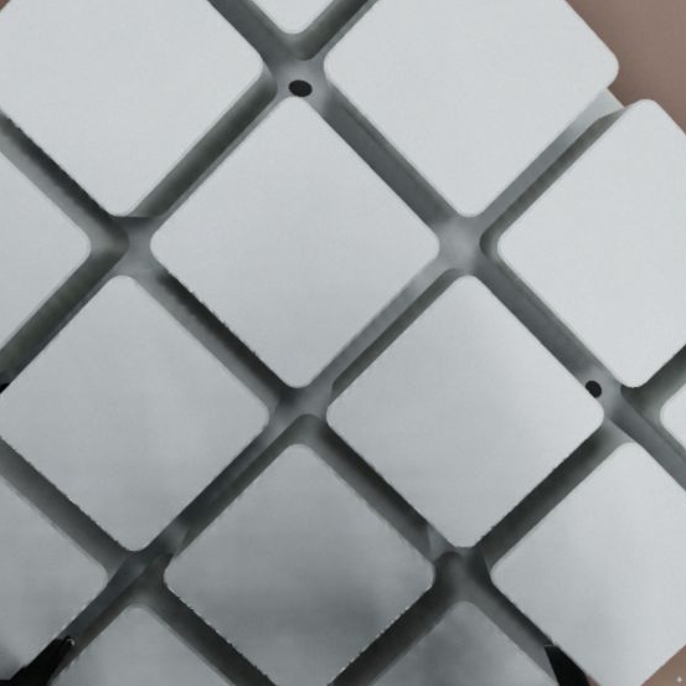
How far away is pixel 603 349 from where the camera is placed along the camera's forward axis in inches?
4.87

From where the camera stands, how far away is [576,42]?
0.12 metres

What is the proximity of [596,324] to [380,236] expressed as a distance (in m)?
0.03

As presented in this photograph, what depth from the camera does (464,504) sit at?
127 mm

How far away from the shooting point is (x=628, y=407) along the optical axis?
5.72 inches

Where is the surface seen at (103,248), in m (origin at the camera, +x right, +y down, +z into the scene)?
(-0.032, -0.013, 0.130)

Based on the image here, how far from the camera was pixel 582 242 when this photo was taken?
12.2 cm

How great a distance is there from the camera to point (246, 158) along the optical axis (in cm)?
12.2

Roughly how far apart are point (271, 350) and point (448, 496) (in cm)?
3.1

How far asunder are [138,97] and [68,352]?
34mm

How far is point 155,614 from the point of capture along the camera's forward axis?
0.427ft

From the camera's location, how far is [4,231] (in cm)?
12.4

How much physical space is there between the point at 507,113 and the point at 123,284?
0.05 metres

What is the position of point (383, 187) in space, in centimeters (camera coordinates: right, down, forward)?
(0.5, -2.0, 12.2)

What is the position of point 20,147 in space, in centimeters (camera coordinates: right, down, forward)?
(-4.4, -2.7, 13.4)

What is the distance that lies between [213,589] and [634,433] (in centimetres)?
6.9

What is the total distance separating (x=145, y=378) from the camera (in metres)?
0.13

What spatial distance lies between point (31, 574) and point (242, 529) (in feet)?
0.10
